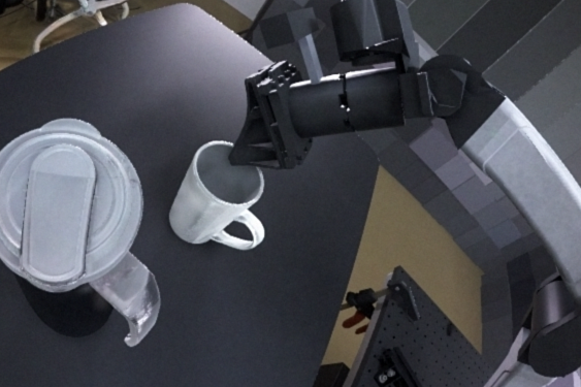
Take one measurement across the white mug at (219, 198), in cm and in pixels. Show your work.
Actual size ≈ 12.5 cm
Opposite edges: (214, 240), (227, 142)
Size in the image = √((227 − 214)² + (240 − 142)²) = 99 px
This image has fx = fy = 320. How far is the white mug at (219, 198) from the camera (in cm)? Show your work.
Depth = focal length × actual size / size in the image = 320 × 12.5 / 99 = 40.4 cm
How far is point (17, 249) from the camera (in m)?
0.105
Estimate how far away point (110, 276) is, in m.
0.145
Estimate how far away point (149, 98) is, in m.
0.499
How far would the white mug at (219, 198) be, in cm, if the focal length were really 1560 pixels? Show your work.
Depth = focal length × actual size / size in the image = 1560 × 12.5 / 99 = 197.0 cm
